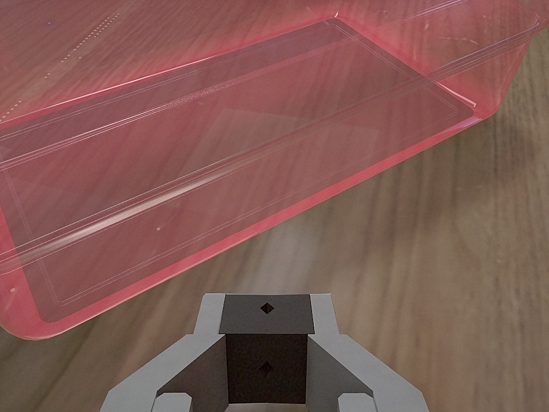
> distance camera the spot at <144, 329>
13.8 cm
> I wonder if the spot at <337, 363> is further away from the camera than the spot at <523, 80>.
No
> What's the camera's distance to the spot at <178, 410>?
7.2 cm
